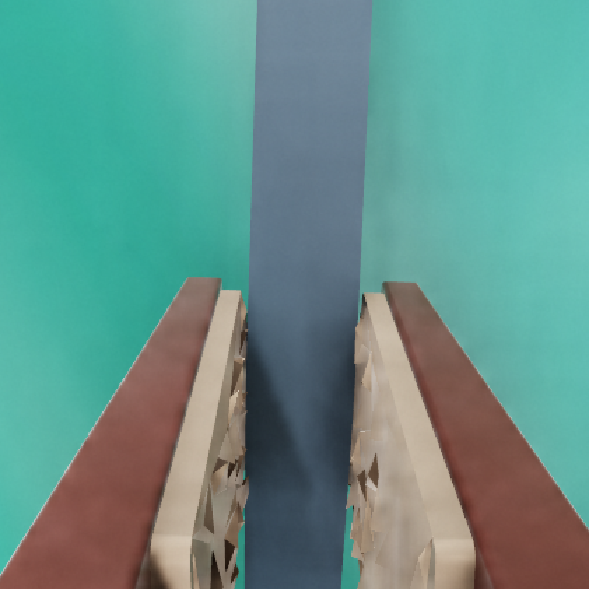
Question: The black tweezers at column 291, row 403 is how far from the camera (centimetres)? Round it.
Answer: 7 cm, roughly.

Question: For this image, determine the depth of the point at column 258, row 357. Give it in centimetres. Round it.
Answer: Somewhere near 7 cm.

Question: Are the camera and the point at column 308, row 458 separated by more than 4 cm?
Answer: Yes

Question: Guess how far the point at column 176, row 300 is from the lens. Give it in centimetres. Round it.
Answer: Somewhere near 6 cm.

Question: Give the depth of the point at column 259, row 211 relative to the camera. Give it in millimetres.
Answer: Roughly 63 mm.

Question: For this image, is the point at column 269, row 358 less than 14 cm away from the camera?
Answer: Yes

